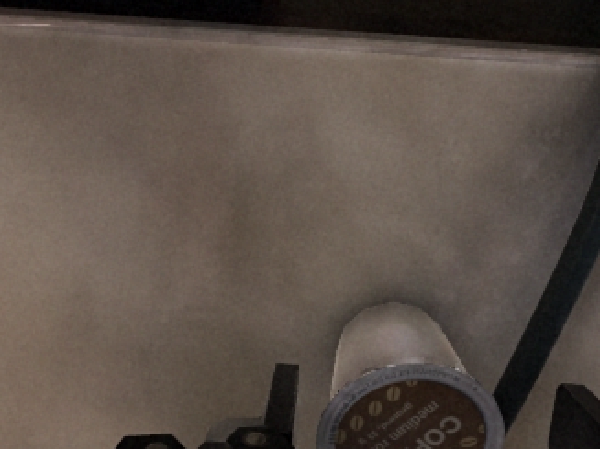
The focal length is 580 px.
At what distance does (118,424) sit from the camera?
0.21 meters

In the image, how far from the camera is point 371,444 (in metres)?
0.15

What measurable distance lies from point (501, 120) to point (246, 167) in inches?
2.91

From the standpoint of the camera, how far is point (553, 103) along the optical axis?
164 millimetres

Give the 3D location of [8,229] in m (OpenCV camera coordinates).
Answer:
(-0.093, 0.002, 0.182)

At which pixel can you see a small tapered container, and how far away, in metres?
(393, 446), 0.150 metres

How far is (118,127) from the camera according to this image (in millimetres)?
169

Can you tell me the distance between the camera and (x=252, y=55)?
16.1 centimetres

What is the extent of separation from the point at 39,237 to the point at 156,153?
0.05 metres

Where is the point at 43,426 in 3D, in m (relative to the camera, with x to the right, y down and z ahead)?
(-0.096, 0.076, 0.210)

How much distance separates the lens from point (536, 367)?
0.16m

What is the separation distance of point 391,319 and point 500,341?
44mm

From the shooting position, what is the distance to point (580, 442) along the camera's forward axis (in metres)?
0.14

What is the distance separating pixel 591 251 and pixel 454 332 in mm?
54

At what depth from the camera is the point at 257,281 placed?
186 mm
